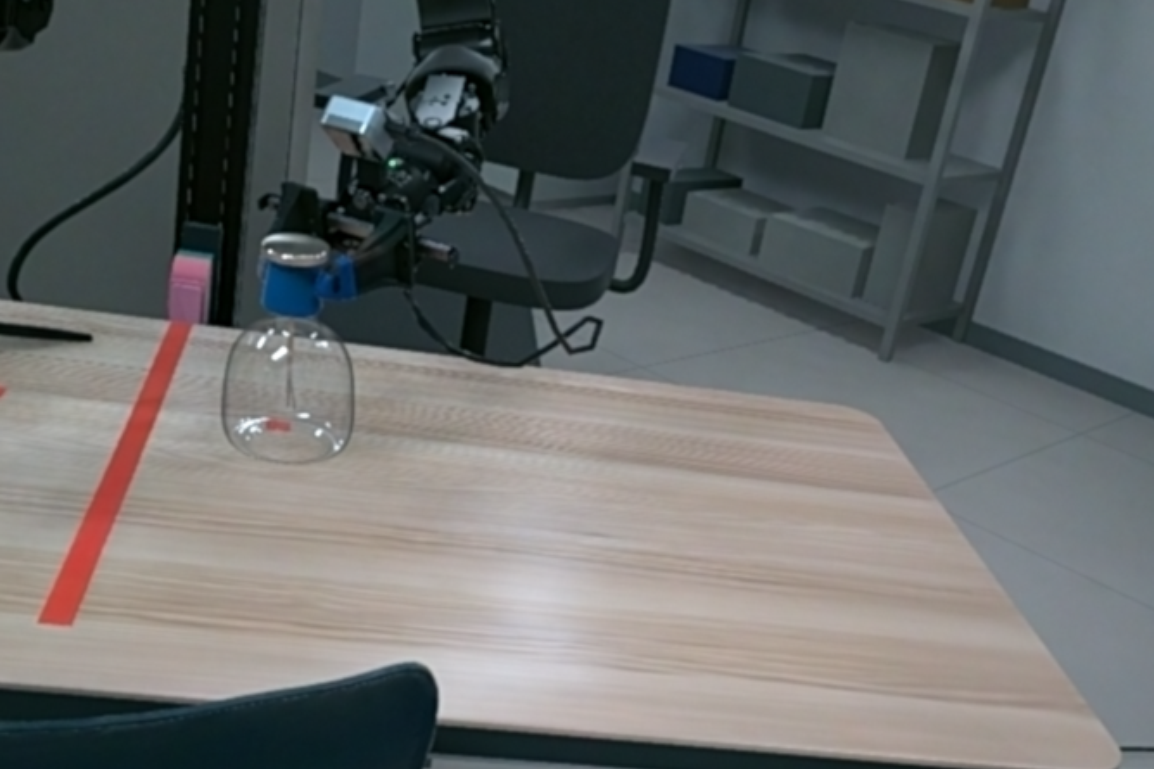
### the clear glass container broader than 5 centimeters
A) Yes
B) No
A

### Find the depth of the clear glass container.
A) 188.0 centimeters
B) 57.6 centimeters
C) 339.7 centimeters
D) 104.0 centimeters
D

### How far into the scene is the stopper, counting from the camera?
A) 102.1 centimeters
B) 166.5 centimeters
A

